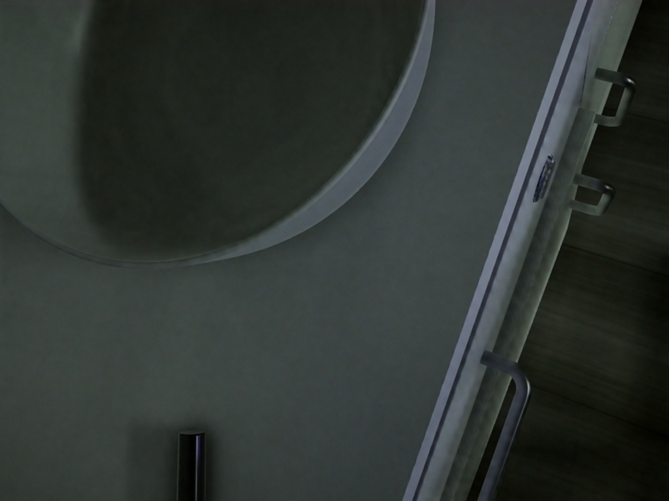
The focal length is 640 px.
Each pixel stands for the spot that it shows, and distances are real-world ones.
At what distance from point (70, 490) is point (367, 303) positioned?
149mm

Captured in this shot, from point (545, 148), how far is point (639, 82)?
86.4 cm

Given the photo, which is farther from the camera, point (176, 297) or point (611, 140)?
point (611, 140)

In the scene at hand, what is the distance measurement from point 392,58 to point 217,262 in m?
0.104

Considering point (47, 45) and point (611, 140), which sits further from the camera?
point (611, 140)

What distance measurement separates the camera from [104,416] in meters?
0.265

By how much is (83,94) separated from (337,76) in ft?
0.350

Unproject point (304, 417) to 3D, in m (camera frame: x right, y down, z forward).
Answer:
(-0.011, 0.062, 0.239)

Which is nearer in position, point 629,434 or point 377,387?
point 377,387

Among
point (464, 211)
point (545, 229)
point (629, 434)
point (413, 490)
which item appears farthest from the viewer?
point (629, 434)

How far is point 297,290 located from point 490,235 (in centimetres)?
7.5

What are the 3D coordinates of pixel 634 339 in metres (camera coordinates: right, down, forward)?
(0.460, 0.137, 0.985)

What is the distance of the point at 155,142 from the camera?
26.4 centimetres

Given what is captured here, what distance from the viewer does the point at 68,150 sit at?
25.2 cm

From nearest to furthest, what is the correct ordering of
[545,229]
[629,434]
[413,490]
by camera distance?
[413,490]
[545,229]
[629,434]

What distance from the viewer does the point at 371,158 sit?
184mm

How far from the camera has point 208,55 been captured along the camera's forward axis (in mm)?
263

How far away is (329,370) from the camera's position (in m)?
0.238

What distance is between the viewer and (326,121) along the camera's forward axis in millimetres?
243

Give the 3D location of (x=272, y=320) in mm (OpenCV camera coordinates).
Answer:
(-24, 27, 247)

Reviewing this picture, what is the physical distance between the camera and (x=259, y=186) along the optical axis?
247mm

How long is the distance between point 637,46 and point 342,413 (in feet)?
3.299

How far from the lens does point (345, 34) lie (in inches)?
9.61
